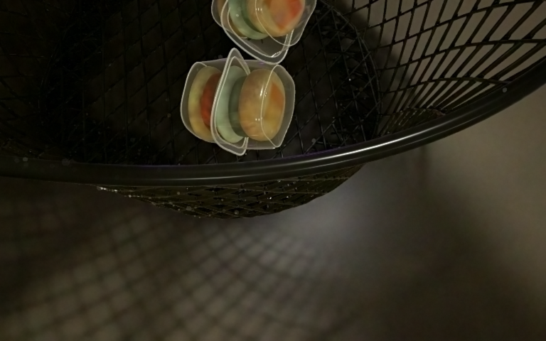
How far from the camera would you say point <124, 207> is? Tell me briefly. I'd estimate 16.9 cm.
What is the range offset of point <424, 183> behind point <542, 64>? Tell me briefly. 11.1 cm more distance.
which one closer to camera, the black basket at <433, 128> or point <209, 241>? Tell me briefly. Closer: the black basket at <433, 128>
